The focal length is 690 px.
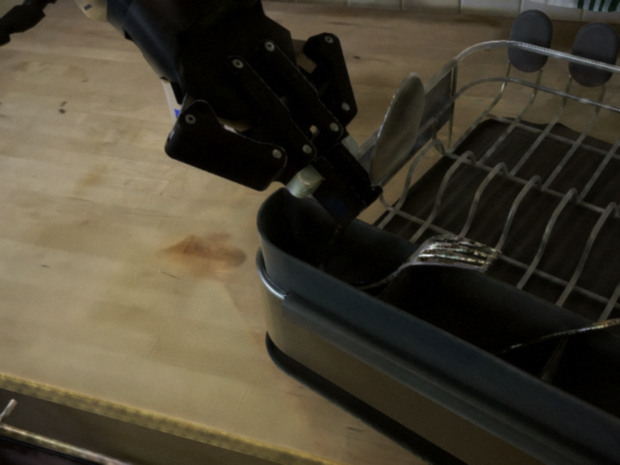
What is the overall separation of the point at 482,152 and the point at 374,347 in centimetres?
32.4

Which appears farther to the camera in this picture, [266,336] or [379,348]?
[266,336]

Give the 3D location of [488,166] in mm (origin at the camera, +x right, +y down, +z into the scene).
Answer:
(166, -61, 637)

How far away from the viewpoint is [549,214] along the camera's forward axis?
580 mm

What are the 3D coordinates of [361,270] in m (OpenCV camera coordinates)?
(0.033, 0.025, 0.442)

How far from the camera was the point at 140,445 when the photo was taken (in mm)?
684

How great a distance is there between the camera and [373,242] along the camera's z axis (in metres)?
0.43

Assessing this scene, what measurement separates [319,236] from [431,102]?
22.3 centimetres

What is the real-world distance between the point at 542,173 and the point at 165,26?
1.315ft

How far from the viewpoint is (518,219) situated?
581 mm

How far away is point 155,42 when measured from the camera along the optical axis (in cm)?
35.8

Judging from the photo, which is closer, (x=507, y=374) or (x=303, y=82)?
(x=507, y=374)

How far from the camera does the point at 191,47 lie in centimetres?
36.1

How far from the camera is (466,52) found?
61.8 centimetres

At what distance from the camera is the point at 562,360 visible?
1.235 feet

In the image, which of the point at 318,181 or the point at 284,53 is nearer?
the point at 318,181

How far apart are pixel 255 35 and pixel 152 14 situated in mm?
60
